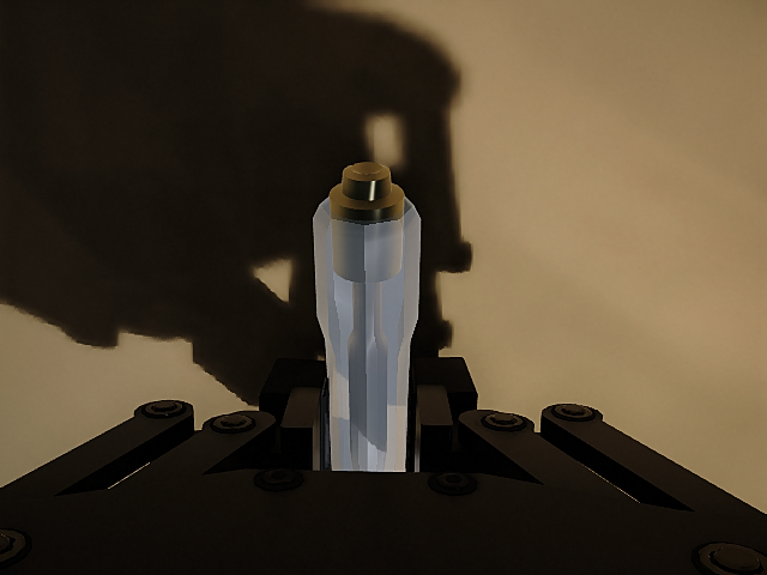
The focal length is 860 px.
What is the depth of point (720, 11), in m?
0.112
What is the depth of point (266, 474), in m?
0.082
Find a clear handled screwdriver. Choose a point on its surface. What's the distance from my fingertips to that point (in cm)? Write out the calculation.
Where the fingertips would meet: pixel (369, 400), depth ≈ 13.9 cm
Clear handled screwdriver: pixel (354, 285), depth ≈ 10.9 cm
Ahead = object depth - fingertip depth = 10.9 - 13.9 = -3.0 cm
Right of the fingertips ≈ -0.1 cm
Down from the fingertips ≈ -1.8 cm
Distance = √(ahead² + right² + down²) = √((-3.0)² + (-0.1)² + (-1.8)²) = 3.5 cm
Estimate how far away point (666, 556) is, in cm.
7.0
